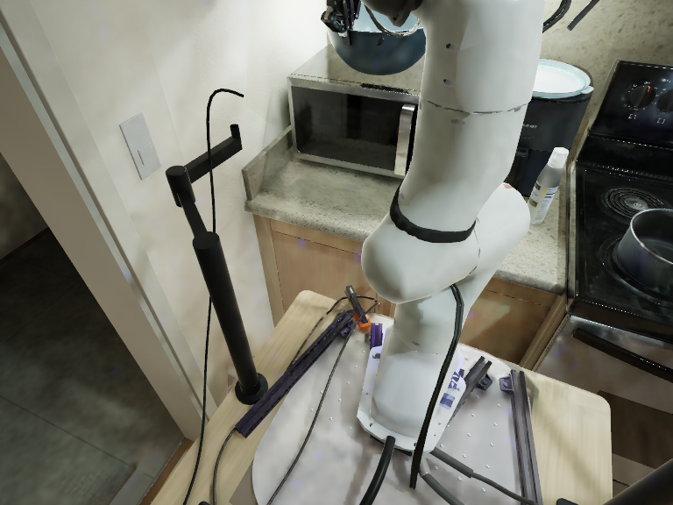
Operator: Less than 200cm from the camera: is that where pixel (229,378) is?
Robot: yes
Operator: Could you figure out which of pixel (27,126) and pixel (131,381) is farther away?
Robot: pixel (131,381)
Operator: Tell me how far it is between pixel (229,378) and pixel (341,209). (in centimetres)
Robot: 66.0cm
Operator: Which is nearest the camera out of pixel (208,475) and pixel (271,292)?
Robot: pixel (208,475)
Operator: Find the distance between pixel (93,55) and the camera. (in centimetres)
Robot: 64.1cm
